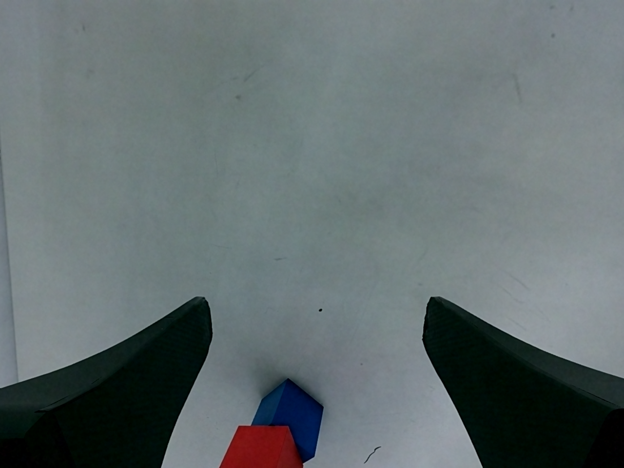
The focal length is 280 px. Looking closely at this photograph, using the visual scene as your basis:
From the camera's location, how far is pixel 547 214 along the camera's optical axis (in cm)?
19.0

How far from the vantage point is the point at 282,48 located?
0.187m

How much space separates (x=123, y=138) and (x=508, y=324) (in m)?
0.350

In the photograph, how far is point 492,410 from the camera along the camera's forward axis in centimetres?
7.6

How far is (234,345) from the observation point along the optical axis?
29.0cm

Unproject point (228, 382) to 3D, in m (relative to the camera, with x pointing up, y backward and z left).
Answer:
(-0.166, -0.311, 0.093)

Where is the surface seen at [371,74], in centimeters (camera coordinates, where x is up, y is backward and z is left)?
(10.4, -18.2, -3.9)

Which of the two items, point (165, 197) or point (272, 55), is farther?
point (165, 197)

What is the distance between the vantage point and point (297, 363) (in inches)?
11.07

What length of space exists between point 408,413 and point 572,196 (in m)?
0.233

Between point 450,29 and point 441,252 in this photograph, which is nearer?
point 450,29

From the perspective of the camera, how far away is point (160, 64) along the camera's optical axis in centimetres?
20.7

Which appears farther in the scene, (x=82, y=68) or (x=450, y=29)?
(x=82, y=68)

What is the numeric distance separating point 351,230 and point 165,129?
17.0 cm

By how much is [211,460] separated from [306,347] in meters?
0.250

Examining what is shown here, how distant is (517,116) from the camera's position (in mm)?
174

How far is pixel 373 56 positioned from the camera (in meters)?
0.179
